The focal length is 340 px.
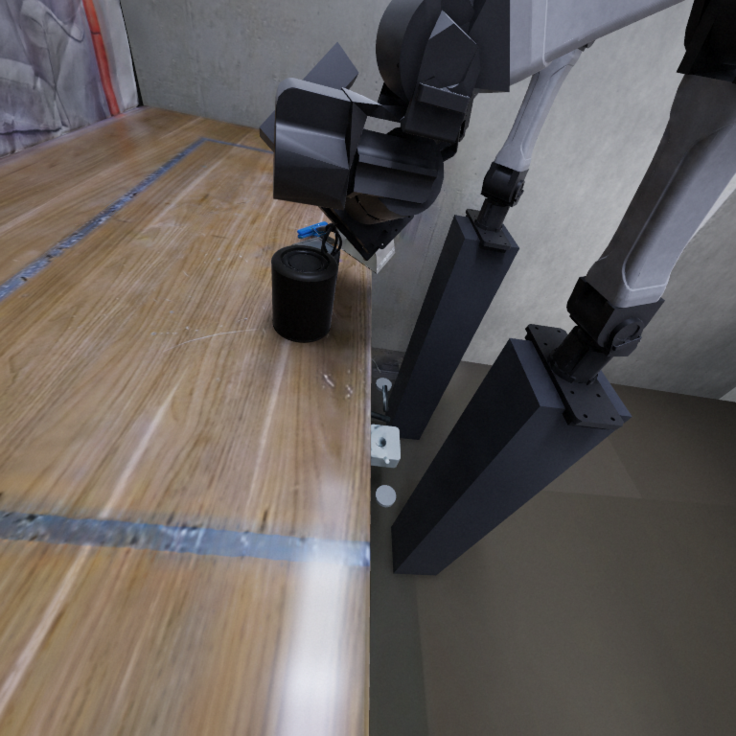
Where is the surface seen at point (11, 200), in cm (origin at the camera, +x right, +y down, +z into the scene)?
(-59.7, -28.1, 57.1)

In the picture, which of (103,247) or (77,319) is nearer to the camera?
(77,319)

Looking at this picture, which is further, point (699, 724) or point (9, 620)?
point (699, 724)

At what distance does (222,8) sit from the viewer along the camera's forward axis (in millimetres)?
945

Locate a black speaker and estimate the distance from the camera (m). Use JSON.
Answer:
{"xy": [316, 277], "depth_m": 0.390}

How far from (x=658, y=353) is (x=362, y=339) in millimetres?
2000

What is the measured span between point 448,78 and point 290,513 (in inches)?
13.17

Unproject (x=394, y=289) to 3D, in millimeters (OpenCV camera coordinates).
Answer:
(120, -356, 1550)

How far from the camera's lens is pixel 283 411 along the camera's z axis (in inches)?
14.83

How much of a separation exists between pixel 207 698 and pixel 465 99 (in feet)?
1.312

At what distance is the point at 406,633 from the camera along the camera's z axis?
3.178 ft

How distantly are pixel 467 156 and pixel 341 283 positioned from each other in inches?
36.59

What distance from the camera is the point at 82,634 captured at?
0.743 ft

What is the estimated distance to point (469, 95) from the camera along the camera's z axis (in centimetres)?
20.1

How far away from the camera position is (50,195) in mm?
606

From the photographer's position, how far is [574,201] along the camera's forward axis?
1274mm

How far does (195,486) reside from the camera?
0.305m

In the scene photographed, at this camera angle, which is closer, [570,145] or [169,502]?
[169,502]
